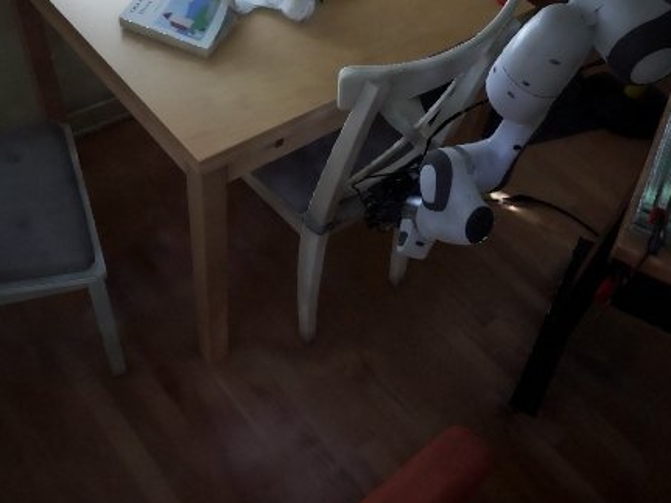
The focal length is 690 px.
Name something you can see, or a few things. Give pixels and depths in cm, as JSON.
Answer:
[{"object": "white chair", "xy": [55, 282], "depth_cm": 132.6}, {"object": "book", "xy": [187, 16], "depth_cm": 135.6}]

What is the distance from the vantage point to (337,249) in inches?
80.07

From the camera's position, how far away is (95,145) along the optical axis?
2.178 meters

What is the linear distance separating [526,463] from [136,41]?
130.7 centimetres

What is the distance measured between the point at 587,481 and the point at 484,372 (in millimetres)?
352

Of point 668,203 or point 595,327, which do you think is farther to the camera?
point 595,327

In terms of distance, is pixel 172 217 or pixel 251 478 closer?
pixel 251 478

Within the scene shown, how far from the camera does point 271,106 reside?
1.272 m

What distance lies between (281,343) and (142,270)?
17.48 inches

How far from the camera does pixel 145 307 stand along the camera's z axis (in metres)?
1.837

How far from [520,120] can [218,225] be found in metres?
0.599

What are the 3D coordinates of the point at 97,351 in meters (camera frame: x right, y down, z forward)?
(-0.603, 0.252, 1.742)

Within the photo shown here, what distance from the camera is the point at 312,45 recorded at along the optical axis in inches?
55.06

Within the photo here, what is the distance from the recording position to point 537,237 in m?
2.157

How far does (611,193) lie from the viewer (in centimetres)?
231.4

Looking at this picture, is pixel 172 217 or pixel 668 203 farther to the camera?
pixel 172 217

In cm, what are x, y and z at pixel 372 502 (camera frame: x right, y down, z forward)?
(4.9, 33.3, 92.3)

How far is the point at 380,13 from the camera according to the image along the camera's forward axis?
149.8cm
